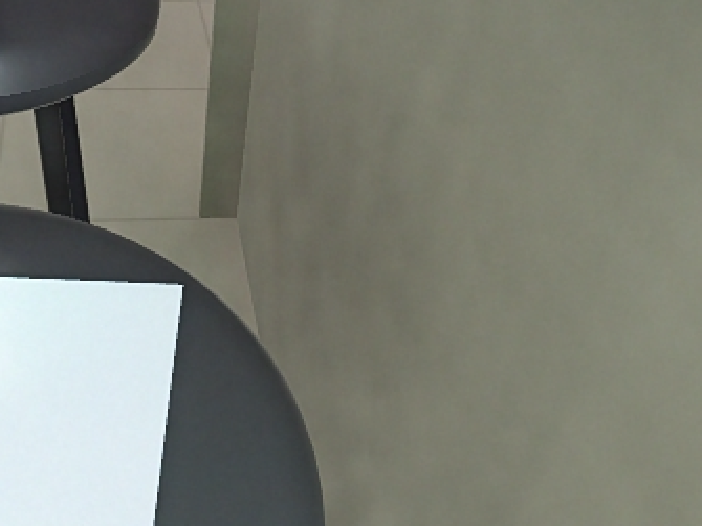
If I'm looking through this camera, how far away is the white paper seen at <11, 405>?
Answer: 31.6 cm
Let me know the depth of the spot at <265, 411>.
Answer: 34.5 cm
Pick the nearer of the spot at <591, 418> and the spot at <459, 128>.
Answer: the spot at <591, 418>
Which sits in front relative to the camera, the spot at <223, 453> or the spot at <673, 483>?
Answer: the spot at <223, 453>
